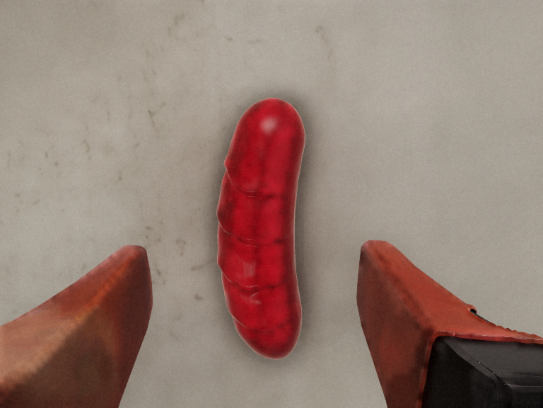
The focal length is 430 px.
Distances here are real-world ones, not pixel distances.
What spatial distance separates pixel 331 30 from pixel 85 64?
9.7cm

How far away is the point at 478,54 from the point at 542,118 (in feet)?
0.12

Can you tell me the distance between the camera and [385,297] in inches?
3.98

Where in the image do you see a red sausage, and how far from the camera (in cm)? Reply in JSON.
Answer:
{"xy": [259, 264], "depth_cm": 14.8}

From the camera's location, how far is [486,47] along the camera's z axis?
0.561 feet

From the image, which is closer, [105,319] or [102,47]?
[105,319]

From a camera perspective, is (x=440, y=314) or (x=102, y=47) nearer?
(x=440, y=314)

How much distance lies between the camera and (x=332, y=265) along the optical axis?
178 millimetres

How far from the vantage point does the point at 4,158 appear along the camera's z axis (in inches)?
6.76

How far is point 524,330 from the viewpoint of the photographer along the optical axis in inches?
7.17

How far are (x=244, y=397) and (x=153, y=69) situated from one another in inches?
5.47

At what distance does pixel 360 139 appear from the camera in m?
0.17

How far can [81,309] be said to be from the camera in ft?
0.28

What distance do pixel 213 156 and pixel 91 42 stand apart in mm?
64

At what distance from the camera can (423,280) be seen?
0.10 m

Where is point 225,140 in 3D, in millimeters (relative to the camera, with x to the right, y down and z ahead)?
(-18, -25, 173)

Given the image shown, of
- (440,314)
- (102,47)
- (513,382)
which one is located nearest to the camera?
(513,382)

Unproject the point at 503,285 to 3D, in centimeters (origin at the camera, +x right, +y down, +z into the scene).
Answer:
(9.6, 3.4, 18.0)
